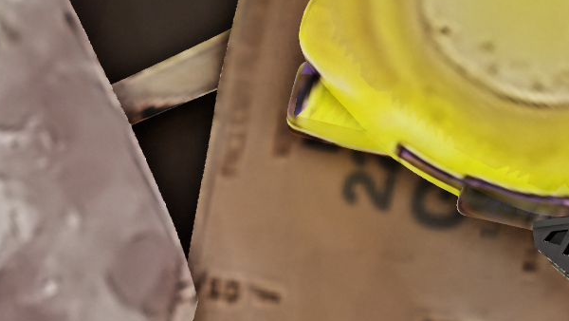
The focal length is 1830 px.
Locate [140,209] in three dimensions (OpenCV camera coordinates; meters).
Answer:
(-0.028, 0.010, 0.361)

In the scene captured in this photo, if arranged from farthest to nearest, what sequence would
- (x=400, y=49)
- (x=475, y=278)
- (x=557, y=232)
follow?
1. (x=475, y=278)
2. (x=400, y=49)
3. (x=557, y=232)

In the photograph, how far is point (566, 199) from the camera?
1.113 ft

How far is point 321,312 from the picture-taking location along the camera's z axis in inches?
14.35

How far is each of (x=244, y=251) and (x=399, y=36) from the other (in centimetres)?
5.6

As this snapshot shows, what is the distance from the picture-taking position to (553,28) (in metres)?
0.34

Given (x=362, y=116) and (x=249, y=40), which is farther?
(x=249, y=40)

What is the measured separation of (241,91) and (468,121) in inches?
2.16

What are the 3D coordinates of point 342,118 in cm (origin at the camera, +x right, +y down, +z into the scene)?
(1.1, -0.8, 35.6)

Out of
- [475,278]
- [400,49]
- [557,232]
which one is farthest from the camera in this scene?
[475,278]

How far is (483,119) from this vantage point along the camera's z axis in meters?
0.34

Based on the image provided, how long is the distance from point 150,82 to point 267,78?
0.03 m

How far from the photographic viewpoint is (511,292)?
36.7 cm

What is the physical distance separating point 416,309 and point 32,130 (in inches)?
3.30

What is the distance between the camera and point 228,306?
1.194ft

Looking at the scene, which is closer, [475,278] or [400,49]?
[400,49]

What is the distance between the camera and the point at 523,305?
36.6 cm

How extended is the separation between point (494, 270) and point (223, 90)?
2.58 inches

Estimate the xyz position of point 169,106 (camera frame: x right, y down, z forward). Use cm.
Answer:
(-2.4, -1.1, 37.8)

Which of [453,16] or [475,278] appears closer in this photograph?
[453,16]

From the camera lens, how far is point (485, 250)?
368 millimetres

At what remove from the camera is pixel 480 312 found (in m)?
0.37

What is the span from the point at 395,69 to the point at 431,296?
0.05 metres
